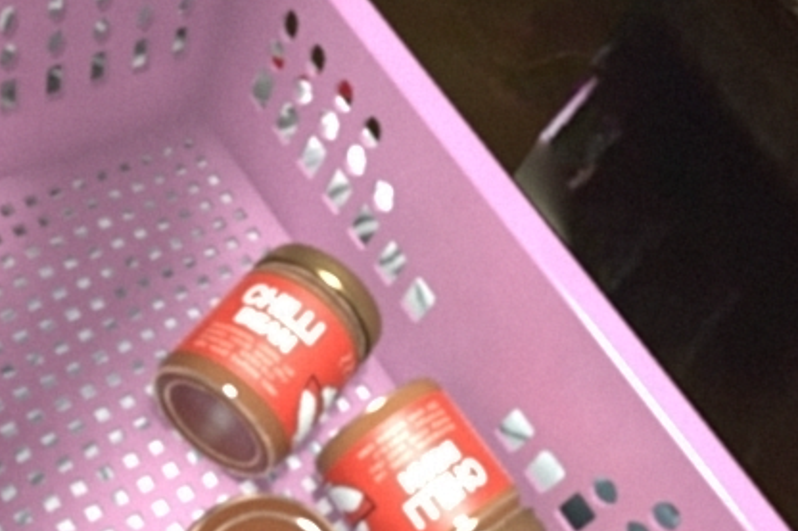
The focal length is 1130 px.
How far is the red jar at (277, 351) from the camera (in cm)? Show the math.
Physical size ≈ 6.8 cm
Endpoints: (190, 446), (335, 289)
Apparent size = √((335 − 190)² + (446 − 289)²) = 214 px
Distance from the camera = focal length × physical size ÷ apparent size = 1130 × 6.8 ÷ 214 = 35.9 cm
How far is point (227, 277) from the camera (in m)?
0.402
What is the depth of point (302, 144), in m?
0.395
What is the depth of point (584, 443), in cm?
34.1
